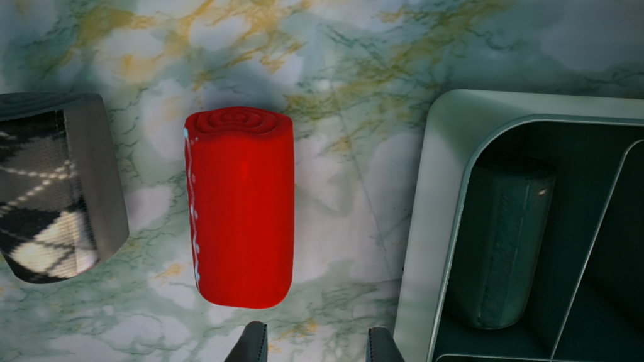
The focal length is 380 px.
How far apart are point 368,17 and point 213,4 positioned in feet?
0.250

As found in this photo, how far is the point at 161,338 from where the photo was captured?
0.263m

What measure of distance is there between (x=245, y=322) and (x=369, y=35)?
0.641 feet

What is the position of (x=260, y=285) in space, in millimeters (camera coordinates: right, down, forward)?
(-29, 50, 184)

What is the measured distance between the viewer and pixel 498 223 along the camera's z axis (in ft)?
0.539

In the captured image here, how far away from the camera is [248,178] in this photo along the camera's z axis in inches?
6.44

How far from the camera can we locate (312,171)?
21.8 centimetres

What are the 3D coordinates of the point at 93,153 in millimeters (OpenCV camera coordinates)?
(-105, -13, 176)

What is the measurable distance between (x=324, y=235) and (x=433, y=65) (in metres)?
0.114

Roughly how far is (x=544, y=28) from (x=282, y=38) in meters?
0.130

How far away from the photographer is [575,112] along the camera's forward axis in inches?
4.98

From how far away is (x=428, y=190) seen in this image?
18.0 centimetres

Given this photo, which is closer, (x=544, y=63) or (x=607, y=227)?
(x=544, y=63)

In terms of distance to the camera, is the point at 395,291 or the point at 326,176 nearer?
the point at 326,176

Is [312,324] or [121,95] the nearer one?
[121,95]

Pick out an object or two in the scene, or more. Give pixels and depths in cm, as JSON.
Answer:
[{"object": "red rolled sock", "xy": [233, 225], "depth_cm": 17.1}]

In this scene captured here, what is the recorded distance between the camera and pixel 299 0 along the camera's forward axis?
0.613 feet

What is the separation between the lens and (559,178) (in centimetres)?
17.7
